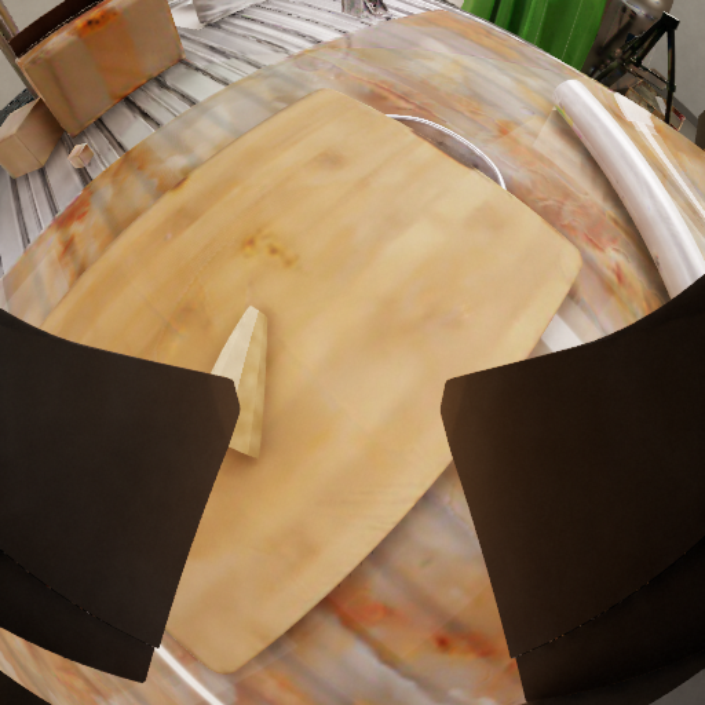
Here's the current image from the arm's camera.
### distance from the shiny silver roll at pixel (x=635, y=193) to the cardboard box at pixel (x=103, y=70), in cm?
~50 cm

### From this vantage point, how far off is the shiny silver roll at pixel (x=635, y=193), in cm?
Roughly 20 cm from the viewpoint.

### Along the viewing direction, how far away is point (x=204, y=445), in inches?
Looks like 3 in.

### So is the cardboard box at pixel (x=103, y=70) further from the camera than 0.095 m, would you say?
Yes

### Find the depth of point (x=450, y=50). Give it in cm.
I'd estimate 29 cm.

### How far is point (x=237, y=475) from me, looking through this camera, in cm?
Depth: 16 cm.

